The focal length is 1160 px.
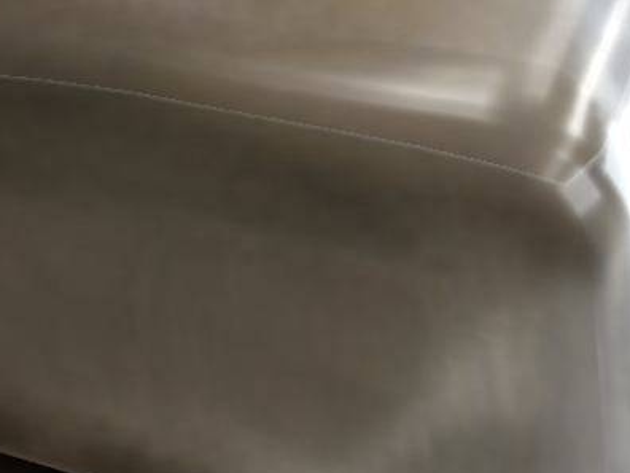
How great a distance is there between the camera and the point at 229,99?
0.121m

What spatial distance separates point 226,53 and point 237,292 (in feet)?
0.085

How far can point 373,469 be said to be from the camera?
0.133m

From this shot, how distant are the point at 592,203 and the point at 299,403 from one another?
0.138 feet

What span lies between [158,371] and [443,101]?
0.049 meters

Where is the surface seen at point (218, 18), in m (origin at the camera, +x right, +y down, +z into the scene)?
(-0.011, -0.024, 0.132)

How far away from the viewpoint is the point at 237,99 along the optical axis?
12.1 centimetres

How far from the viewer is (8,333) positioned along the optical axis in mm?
145

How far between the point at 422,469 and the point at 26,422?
0.176ft

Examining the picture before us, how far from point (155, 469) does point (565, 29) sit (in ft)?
0.241

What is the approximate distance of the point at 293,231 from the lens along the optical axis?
0.122 m

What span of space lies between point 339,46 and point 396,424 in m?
0.042

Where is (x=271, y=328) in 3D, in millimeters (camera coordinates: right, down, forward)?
(-5, 10, 130)

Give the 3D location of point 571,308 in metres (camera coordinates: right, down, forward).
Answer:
(0.026, 0.007, 0.116)

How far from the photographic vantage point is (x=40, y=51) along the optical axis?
128mm

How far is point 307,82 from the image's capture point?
0.395 ft

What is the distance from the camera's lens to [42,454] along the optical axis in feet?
0.507

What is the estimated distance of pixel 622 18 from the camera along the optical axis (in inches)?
5.18
